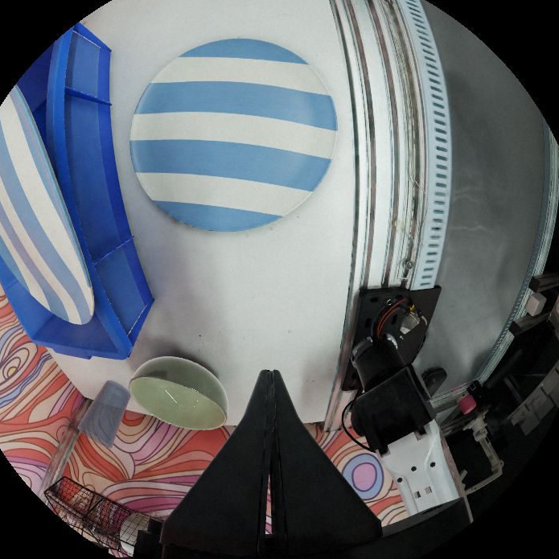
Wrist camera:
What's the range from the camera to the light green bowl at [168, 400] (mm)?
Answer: The range from the camera to the light green bowl at [168, 400] is 311 millimeters.
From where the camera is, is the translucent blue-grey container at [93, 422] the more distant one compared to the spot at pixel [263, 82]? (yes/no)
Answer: Yes
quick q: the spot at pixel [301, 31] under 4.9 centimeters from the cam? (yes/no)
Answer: No
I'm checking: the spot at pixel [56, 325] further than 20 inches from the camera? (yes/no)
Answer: No
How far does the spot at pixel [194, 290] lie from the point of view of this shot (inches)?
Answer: Measured from the camera, the spot at pixel [194, 290] is 9.7 inches away.
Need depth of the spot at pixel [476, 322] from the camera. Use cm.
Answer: The spot at pixel [476, 322] lies at roughly 30.7 centimeters from the camera.
